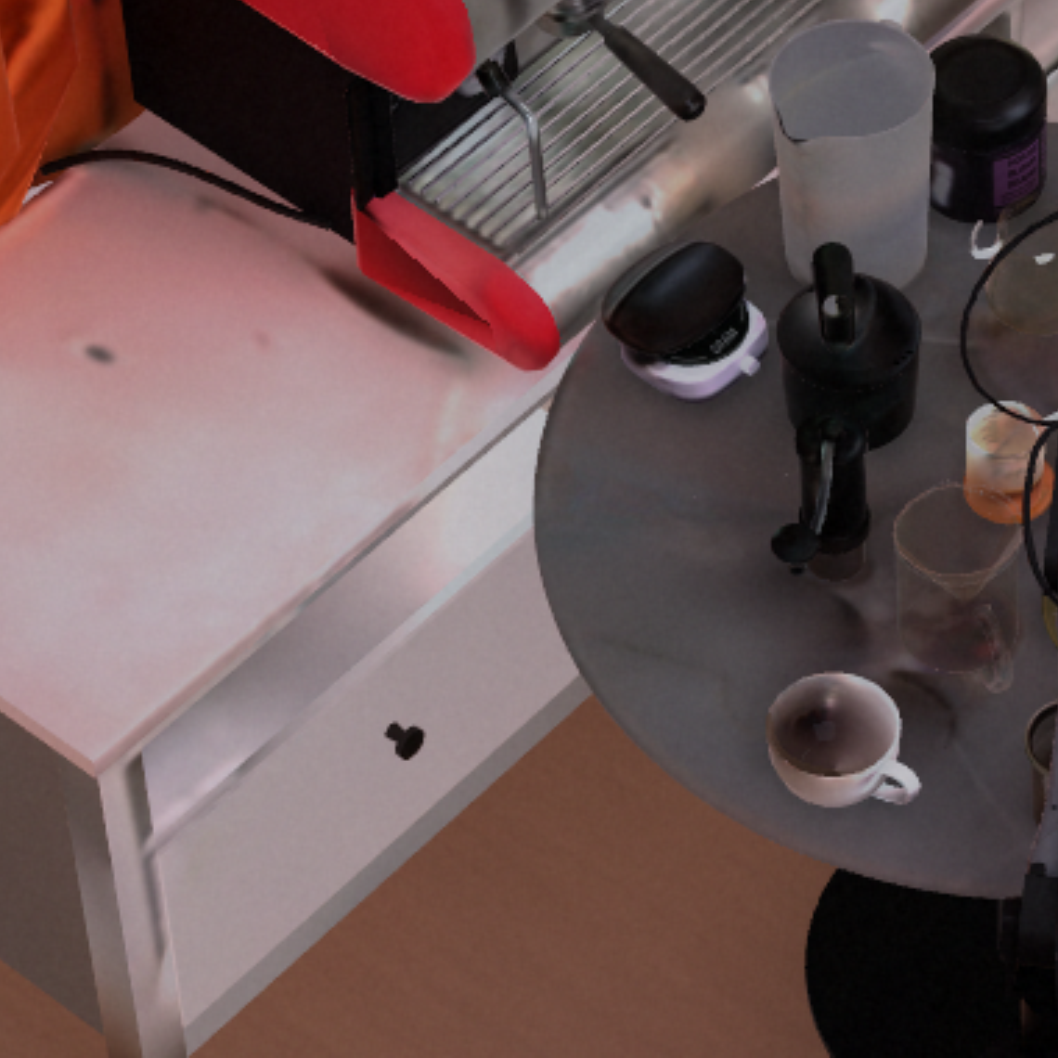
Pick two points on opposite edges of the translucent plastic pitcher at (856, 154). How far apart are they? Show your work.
Actual size: about 12.1 cm
Edge pixels: (777, 154), (929, 154)
Size in pixels = 929 - 777 = 152 px
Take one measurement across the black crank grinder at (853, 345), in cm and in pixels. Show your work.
Actual size: about 11.2 cm
Edge pixels: (776, 341), (918, 350)
Size in pixels = sqrt((918 - 776)^2 + (350 - 341)^2) = 142 px
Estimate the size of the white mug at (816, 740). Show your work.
Actual size: about 9.8 cm
Edge pixels: (768, 743), (898, 737)
Size in pixels = sqrt((898 - 768)^2 + (743 - 737)^2) = 130 px
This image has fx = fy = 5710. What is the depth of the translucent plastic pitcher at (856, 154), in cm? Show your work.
Distance = focal length * actual size / size in pixels = 5710 * 12.1 / 152 = 454.5 cm
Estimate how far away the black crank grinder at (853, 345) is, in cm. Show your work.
Distance = focal length * actual size / size in pixels = 5710 * 11.2 / 142 = 450.4 cm
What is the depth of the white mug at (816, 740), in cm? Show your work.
Distance = focal length * actual size / size in pixels = 5710 * 9.8 / 130 = 430.4 cm
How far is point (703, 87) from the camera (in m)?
4.780
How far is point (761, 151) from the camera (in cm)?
477.5
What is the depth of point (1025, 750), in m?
4.240
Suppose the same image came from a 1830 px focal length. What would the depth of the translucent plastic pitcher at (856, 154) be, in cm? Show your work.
Distance = focal length * actual size / size in pixels = 1830 * 12.1 / 152 = 145.7 cm
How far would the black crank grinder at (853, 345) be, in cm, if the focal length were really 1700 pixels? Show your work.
Distance = focal length * actual size / size in pixels = 1700 * 11.2 / 142 = 134.1 cm
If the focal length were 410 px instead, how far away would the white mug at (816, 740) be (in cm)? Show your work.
Distance = focal length * actual size / size in pixels = 410 * 9.8 / 130 = 30.9 cm
